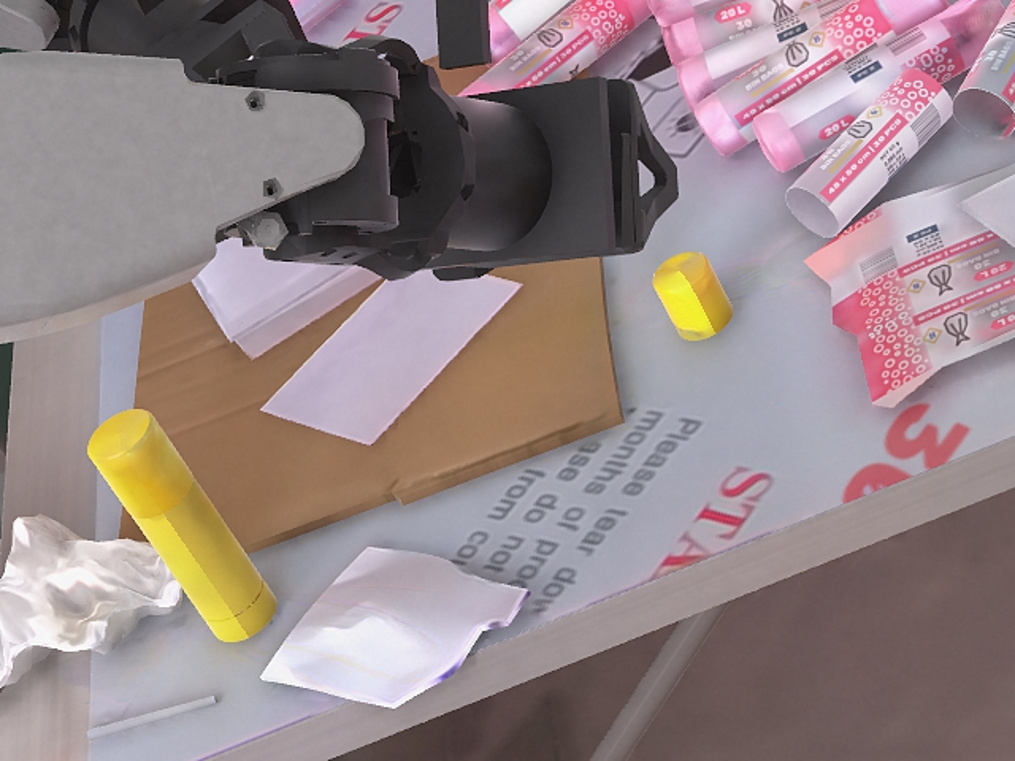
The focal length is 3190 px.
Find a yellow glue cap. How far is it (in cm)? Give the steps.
Location: (690, 308)
Edge pixels: (673, 256), (712, 335)
Apparent size = sqrt((712 - 673)^2 + (335 - 256)^2) = 88 px
True size ≈ 3.8 cm
Distance = focal length * true size / apparent size = 3190 * 3.8 / 88 = 137.8 cm
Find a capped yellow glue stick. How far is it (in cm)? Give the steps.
Location: (197, 552)
Edge pixels: (179, 584), (239, 543)
Apparent size = sqrt((239 - 179)^2 + (584 - 543)^2) = 73 px
True size ≈ 3.0 cm
Distance = focal length * true size / apparent size = 3190 * 3.0 / 73 = 131.1 cm
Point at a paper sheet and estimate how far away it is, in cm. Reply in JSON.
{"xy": [359, 279], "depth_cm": 149.5}
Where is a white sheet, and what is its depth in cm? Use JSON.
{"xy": [338, 390], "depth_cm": 143.4}
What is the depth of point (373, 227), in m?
1.12
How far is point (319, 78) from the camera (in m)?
1.09
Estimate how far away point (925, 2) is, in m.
1.41
